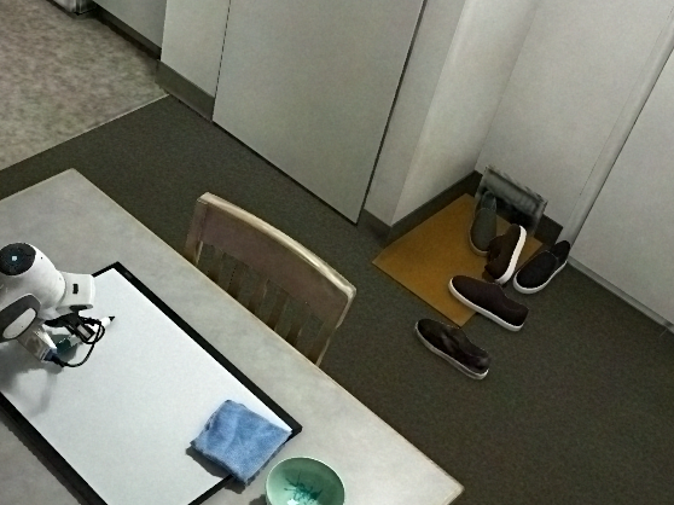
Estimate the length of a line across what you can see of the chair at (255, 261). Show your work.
True size ≈ 42.2 cm
Edges: (193, 210), (336, 327)
Apparent size = √((336 − 193)² + (327 − 210)²) = 185 px
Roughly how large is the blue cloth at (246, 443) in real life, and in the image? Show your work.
True size ≈ 14.4 cm
Edges: (211, 415), (268, 460)
Apparent size = √((268 − 211)² + (460 − 415)²) = 73 px
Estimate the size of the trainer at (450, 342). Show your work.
True size ≈ 27.2 cm
Edges: (418, 322), (487, 367)
Apparent size = √((487 − 418)² + (367 − 322)²) = 82 px
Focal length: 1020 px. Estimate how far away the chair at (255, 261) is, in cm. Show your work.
Distance from the camera = focal length × true size / apparent size = 1020 × 42.2 / 185 = 232.7 cm
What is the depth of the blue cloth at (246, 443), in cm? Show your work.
Distance from the camera = focal length × true size / apparent size = 1020 × 14.4 / 73 = 201.2 cm
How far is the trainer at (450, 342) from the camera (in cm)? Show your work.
Distance from the camera = focal length × true size / apparent size = 1020 × 27.2 / 82 = 338.3 cm
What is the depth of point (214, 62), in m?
3.799
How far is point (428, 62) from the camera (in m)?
3.133
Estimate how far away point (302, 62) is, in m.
3.487
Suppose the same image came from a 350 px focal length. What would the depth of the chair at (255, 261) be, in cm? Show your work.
Distance from the camera = focal length × true size / apparent size = 350 × 42.2 / 185 = 79.8 cm
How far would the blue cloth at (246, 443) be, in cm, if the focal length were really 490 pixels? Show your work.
Distance from the camera = focal length × true size / apparent size = 490 × 14.4 / 73 = 96.7 cm
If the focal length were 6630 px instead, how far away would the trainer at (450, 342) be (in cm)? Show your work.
Distance from the camera = focal length × true size / apparent size = 6630 × 27.2 / 82 = 2199.2 cm
